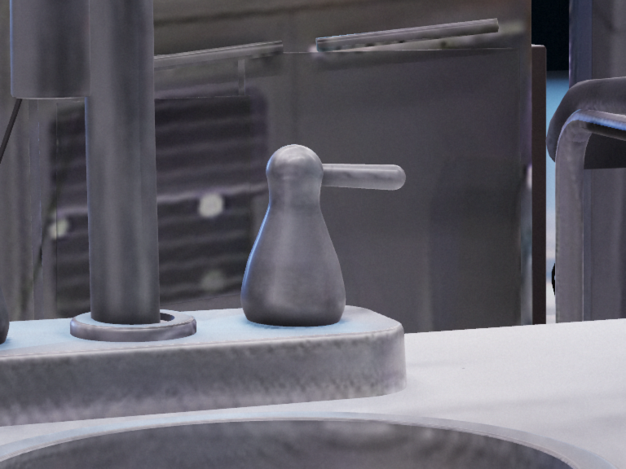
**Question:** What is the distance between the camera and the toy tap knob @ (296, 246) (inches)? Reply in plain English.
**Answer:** About 26.7 inches from the camera.

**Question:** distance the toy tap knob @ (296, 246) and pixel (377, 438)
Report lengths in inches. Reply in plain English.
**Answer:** Somewhere around 2.8 inches.

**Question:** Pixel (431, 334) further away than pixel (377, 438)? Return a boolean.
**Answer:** true

